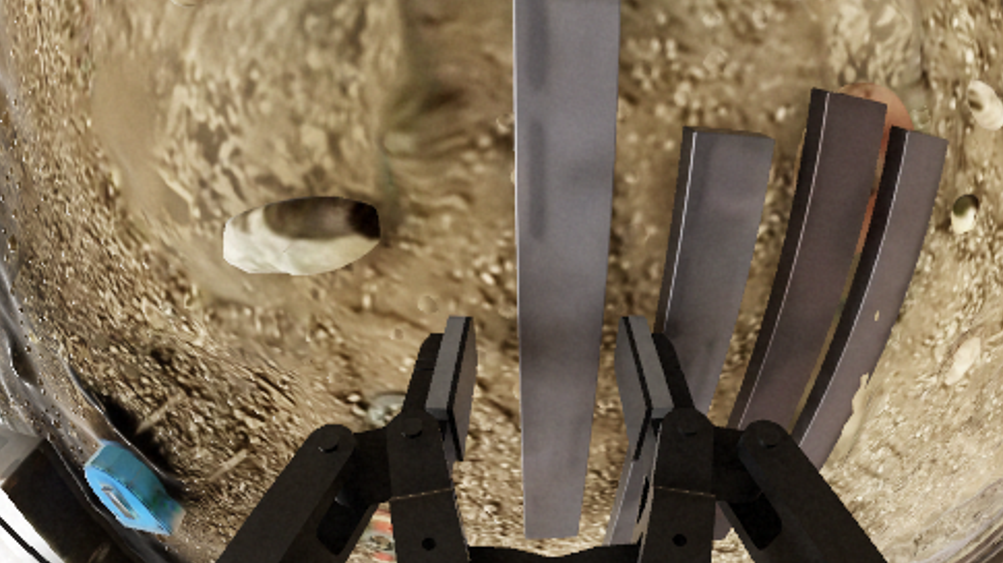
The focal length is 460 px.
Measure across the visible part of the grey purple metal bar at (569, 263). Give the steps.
Real span ≈ 2.4 cm
Opposite edges: (517, 263), (608, 263)
Apparent span = 608 - 517 = 91 px
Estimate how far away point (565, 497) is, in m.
0.168
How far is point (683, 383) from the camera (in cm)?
11.0
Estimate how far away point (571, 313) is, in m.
0.129
